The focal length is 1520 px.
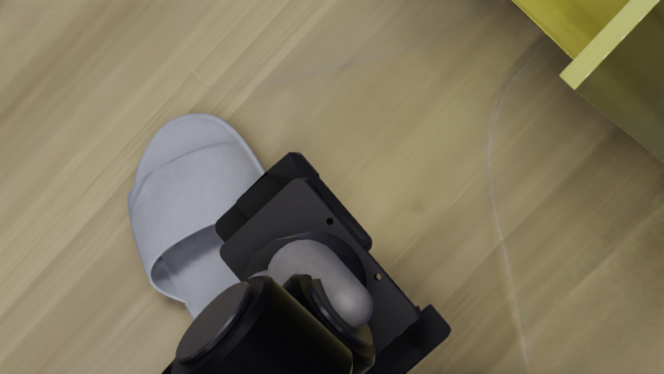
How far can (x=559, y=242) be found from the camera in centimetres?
97.9

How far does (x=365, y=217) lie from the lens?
1.05 metres

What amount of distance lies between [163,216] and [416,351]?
0.956 feet

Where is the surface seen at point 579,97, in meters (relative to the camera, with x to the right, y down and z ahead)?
(0.162, -0.059, 0.996)

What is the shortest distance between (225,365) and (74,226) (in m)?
0.55

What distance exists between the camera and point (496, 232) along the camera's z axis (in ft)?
3.29

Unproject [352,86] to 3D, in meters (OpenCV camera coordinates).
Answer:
(0.014, -0.072, 1.082)

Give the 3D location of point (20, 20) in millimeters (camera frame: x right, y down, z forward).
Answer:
(-256, -137, 1250)

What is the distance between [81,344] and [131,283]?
0.06m

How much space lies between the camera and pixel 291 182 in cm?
83.5

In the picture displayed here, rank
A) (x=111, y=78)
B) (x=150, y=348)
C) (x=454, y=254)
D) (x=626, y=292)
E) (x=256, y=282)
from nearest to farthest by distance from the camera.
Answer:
1. (x=256, y=282)
2. (x=626, y=292)
3. (x=454, y=254)
4. (x=150, y=348)
5. (x=111, y=78)

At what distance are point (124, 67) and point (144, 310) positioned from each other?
0.20m

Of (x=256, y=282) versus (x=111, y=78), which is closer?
(x=256, y=282)

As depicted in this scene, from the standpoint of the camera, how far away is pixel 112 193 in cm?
116.2

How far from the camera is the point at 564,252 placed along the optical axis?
38.41 inches

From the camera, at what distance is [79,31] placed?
3.990 feet

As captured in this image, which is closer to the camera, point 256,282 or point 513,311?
point 256,282

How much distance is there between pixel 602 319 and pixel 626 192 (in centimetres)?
8.2

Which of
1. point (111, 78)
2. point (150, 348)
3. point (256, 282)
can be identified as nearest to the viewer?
point (256, 282)

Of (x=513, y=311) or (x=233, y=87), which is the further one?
(x=233, y=87)

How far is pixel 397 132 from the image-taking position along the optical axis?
1055 mm

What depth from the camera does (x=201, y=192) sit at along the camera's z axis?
106.8 centimetres

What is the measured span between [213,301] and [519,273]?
1.138 feet
